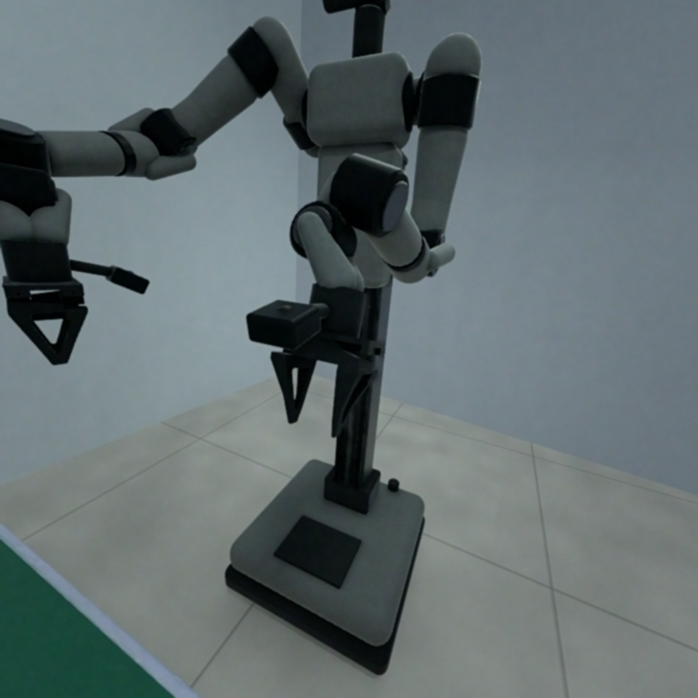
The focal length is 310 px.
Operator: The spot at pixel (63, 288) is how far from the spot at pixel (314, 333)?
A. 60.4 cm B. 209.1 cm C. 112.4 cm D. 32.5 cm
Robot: D
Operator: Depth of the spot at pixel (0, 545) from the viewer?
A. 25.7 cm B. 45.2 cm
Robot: A
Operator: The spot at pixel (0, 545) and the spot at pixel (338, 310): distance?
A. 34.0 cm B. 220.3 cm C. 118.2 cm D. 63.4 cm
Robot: A
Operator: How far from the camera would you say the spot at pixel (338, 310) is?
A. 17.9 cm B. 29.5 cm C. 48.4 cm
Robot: B
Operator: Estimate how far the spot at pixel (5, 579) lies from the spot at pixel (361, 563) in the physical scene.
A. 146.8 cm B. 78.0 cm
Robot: B
